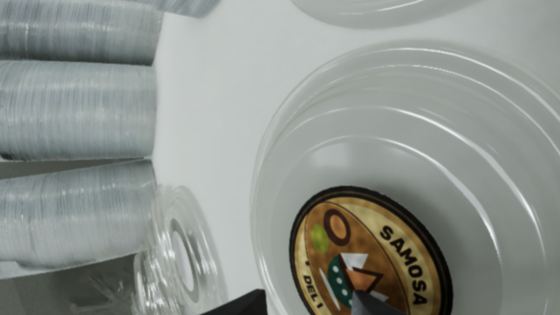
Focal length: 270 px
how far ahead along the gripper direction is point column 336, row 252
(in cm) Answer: 1.0
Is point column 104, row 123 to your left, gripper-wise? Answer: yes
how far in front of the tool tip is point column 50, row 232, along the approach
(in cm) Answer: 14.0
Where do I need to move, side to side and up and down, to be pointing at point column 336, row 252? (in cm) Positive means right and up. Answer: 0.9, 1.5
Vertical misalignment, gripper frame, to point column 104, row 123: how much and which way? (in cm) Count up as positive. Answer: 6.1
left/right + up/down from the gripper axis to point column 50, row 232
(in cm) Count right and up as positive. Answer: -34.9, -8.6
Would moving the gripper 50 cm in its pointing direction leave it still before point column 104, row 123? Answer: no
